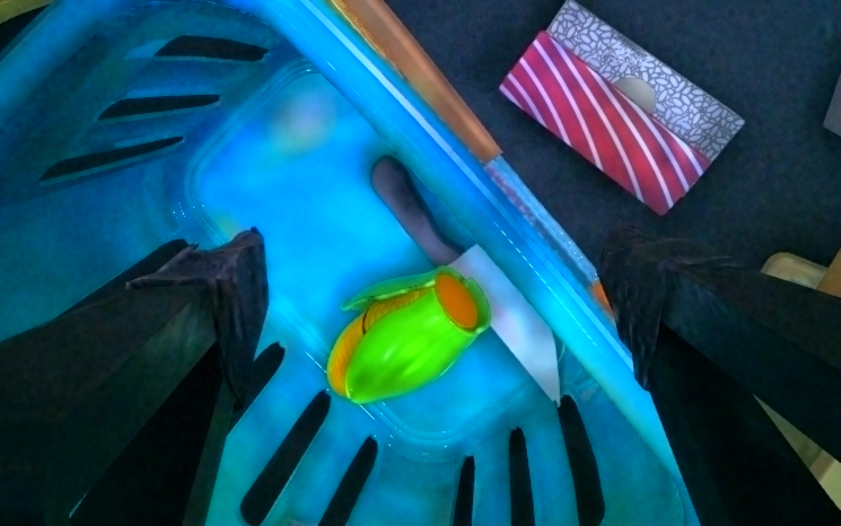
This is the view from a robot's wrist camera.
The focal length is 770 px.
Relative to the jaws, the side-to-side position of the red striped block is 3.0 inches to the right.
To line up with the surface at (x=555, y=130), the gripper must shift right.
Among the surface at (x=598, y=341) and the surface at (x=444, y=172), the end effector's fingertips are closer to the surface at (x=444, y=172).
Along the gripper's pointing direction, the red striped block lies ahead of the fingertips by 4.8 inches.
